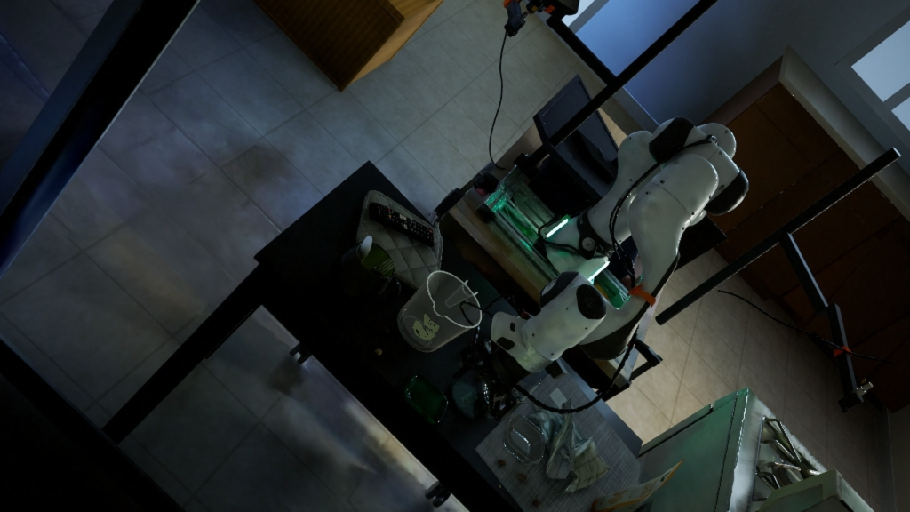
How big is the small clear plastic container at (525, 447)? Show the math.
True span: about 9.3 cm
Opposite edges: (505, 425), (542, 455)
Span in pixels = sqrt((542 - 505)^2 + (455 - 425)^2) = 48 px
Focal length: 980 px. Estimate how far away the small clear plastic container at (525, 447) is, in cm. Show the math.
Distance = focal length * true span / span in pixels = 980 * 9.3 / 48 = 189.9 cm
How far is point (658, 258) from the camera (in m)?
1.81
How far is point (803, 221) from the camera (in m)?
2.42
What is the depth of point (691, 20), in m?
2.31
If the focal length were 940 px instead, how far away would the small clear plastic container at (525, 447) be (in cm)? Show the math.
Distance = focal length * true span / span in pixels = 940 * 9.3 / 48 = 182.1 cm
